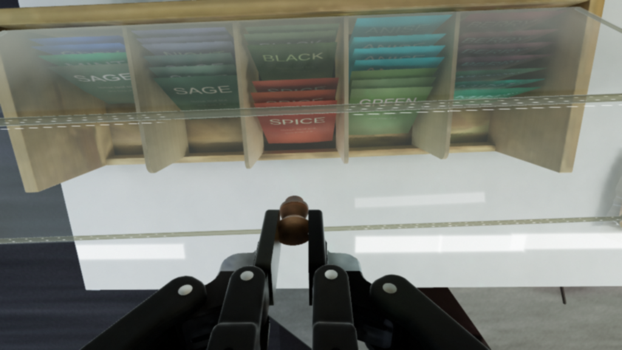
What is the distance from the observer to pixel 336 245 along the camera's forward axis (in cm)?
33.7

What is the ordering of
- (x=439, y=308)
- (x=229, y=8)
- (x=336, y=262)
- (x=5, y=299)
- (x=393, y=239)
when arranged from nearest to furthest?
(x=439, y=308) < (x=336, y=262) < (x=229, y=8) < (x=393, y=239) < (x=5, y=299)

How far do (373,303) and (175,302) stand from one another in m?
0.061

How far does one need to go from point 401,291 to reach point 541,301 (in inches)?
65.71

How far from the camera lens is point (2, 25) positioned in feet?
0.617

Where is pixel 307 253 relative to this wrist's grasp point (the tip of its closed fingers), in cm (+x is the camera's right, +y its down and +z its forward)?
(0.4, 5.7, 18.6)

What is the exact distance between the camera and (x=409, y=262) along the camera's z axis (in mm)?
343

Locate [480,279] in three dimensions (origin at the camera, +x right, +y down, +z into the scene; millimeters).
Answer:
(181, 112, 349)

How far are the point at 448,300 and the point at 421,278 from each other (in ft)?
1.568

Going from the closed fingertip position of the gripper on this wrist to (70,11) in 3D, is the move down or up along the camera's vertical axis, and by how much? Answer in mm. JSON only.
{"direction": "up", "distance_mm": 118}

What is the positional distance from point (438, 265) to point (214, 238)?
0.774 ft

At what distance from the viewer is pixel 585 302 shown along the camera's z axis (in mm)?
1384

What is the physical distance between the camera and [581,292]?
137.0 centimetres

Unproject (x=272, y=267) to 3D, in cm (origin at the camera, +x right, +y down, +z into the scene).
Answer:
(-1.4, 3.4, 12.1)

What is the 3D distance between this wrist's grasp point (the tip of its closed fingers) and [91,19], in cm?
16.7

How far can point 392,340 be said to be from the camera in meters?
0.106

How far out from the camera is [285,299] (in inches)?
54.09

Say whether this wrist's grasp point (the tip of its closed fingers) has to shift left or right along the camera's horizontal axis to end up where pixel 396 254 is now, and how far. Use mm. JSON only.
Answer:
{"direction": "right", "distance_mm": 97}

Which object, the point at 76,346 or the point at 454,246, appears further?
the point at 76,346

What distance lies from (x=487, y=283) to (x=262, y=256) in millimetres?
322

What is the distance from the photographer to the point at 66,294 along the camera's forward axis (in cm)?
136.4

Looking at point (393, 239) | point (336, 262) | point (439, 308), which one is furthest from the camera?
point (393, 239)

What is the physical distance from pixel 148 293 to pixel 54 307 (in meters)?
0.413

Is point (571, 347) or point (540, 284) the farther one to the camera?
point (571, 347)

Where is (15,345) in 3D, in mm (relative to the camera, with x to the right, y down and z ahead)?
(-1303, 751, 1439)

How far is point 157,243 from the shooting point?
0.336 metres
